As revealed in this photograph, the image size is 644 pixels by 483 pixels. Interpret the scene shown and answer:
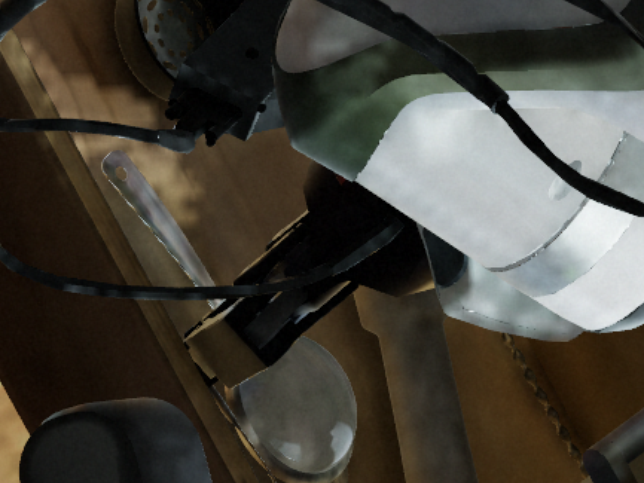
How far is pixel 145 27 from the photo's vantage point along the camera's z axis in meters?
2.24

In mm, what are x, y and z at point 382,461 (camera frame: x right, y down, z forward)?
(26, 95, 2267)

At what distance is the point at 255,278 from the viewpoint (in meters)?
2.12

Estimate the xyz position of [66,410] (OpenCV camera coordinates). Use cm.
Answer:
(-5.2, 3.5, 107.4)

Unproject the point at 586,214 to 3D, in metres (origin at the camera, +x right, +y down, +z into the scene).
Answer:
(0.096, -0.010, 1.895)

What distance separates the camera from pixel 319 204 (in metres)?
2.07

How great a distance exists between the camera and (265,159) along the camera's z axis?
2266 millimetres

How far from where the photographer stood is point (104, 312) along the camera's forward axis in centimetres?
211.0

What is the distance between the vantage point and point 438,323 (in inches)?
88.92

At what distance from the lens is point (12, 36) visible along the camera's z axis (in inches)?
82.23

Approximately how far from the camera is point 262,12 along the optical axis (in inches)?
80.34

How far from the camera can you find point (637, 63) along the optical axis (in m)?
1.74
